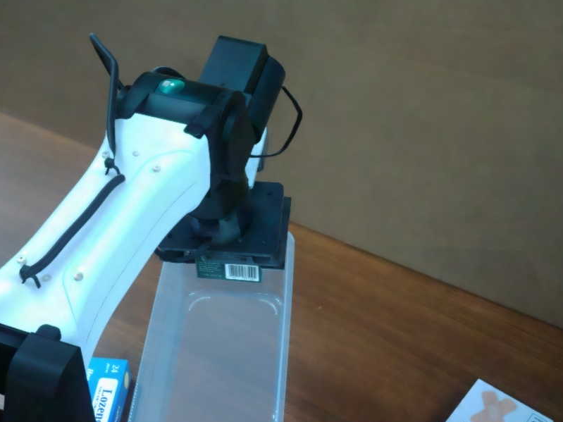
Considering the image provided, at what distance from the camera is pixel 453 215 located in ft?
3.019

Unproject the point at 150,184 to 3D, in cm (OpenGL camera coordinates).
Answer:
(-7.6, 1.5, -49.5)

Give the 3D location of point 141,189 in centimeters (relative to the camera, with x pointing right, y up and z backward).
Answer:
(-8.0, 1.2, -49.1)

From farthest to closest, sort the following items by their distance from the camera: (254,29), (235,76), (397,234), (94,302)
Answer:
(397,234)
(254,29)
(235,76)
(94,302)

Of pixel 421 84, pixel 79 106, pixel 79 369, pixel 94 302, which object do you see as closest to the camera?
pixel 79 369

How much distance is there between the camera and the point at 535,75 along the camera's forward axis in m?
0.760

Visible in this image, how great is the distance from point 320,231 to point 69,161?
359mm

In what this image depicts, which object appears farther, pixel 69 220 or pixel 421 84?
pixel 421 84

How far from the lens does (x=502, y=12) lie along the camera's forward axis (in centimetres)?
73.8

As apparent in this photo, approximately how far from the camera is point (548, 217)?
855mm

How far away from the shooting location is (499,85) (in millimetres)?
786

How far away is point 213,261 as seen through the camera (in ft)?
2.388

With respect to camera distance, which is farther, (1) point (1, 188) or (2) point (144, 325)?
(1) point (1, 188)

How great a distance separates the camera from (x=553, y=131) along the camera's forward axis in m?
0.788

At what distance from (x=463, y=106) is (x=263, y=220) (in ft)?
0.784

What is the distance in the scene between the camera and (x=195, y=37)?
948mm

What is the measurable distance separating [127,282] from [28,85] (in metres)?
0.763

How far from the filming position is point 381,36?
81.8 centimetres

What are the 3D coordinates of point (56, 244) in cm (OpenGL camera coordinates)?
(-11.7, -1.7, -44.3)

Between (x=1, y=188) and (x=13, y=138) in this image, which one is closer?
(x=1, y=188)

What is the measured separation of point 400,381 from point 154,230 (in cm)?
46.1

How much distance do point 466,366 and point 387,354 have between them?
8.2 cm

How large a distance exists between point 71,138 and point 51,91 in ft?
0.238
